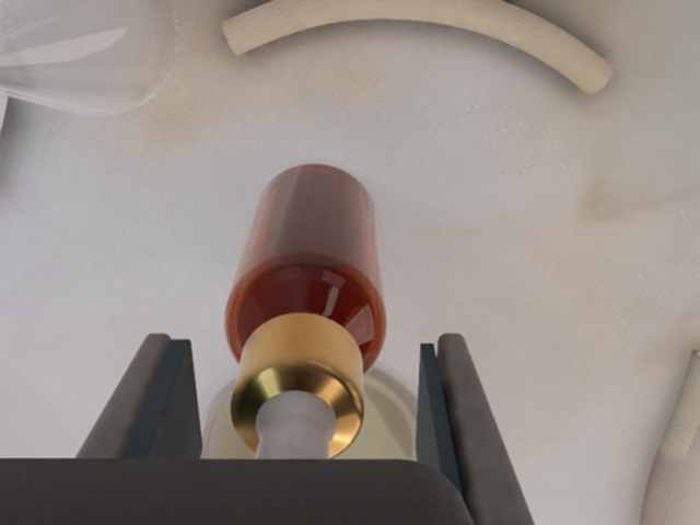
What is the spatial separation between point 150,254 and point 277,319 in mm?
79

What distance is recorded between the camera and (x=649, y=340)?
0.200 meters

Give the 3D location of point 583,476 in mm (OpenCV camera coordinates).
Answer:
(70, 64, 221)

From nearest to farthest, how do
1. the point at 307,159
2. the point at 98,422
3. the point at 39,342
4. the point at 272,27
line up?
the point at 98,422 → the point at 272,27 → the point at 307,159 → the point at 39,342

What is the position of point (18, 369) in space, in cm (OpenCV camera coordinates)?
(-9.2, 3.0, 20.3)

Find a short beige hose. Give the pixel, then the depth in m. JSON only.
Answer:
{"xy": [259, 33], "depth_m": 0.157}

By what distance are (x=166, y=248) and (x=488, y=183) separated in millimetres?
82

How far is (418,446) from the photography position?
11.6 centimetres

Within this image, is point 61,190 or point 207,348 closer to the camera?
point 61,190

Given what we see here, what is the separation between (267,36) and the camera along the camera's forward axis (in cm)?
15.8

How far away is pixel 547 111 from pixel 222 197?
81 millimetres

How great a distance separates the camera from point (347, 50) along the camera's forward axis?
6.53 inches

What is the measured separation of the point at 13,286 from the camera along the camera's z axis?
0.192 metres

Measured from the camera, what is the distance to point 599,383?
20.6cm

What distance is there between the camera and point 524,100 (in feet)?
0.561

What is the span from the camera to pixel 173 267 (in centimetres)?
19.0

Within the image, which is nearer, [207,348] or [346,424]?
[346,424]
